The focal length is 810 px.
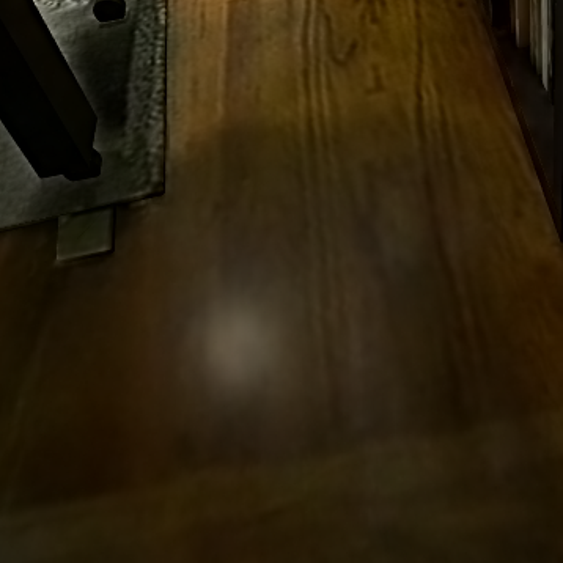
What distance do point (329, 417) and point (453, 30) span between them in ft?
2.12

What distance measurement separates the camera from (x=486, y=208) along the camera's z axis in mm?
966

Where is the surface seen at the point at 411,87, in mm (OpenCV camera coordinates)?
(185, -277, 1127)

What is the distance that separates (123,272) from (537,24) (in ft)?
1.97

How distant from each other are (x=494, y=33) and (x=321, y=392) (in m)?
0.57

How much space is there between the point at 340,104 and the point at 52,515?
0.63 metres

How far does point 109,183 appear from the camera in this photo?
1.14 metres

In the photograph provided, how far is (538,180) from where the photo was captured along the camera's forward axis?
97.2 centimetres

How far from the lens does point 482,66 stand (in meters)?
1.12

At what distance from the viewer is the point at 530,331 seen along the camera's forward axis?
2.802ft

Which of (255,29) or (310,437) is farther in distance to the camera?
(255,29)

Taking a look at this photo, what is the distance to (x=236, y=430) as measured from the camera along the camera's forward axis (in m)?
0.88

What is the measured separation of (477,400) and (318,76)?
578mm

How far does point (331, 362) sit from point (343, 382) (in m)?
0.03

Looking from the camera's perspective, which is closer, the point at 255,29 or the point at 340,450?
the point at 340,450

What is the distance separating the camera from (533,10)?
956mm

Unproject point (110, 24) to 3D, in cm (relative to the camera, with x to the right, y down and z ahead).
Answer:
(-28.3, -43.2, 137.5)

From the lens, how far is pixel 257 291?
97.7 centimetres

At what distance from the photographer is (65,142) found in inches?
41.75

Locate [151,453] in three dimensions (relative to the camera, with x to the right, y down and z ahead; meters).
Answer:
(-0.129, 0.174, 0.886)
